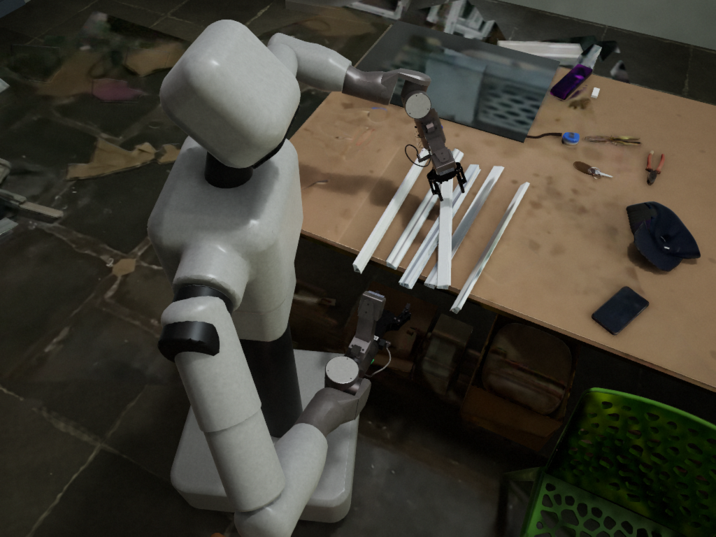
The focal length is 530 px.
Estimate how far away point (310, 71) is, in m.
1.195
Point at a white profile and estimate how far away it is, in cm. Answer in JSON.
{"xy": [447, 201], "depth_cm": 143.3}
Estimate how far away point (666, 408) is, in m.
1.079
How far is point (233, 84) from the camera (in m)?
0.625
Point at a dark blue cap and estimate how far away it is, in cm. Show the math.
Position in the image: (663, 225)
Opposite edges: (644, 202), (676, 266)
Size in the image = sqrt((676 - 644)**2 + (266 - 202)**2) = 72 px
True size ~ 18.5 cm
Distance from the camera = focal length * true size / size in the image = 530 * 18.5 / 72 = 136.2 cm
